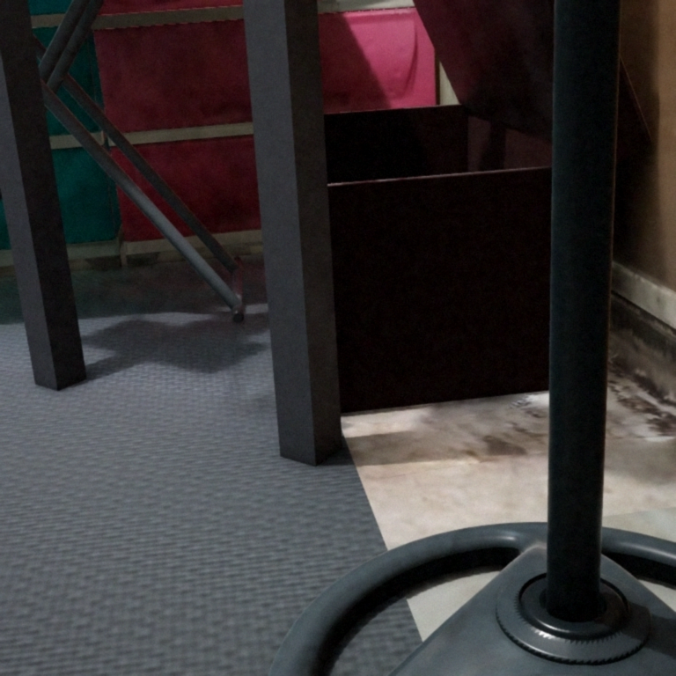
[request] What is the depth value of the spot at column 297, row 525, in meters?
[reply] Approximately 0.92 m.
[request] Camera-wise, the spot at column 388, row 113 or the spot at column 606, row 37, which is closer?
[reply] The spot at column 606, row 37.
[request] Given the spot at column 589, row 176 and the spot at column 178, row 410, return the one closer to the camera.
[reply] The spot at column 589, row 176.
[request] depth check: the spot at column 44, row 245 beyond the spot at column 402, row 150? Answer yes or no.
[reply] No.
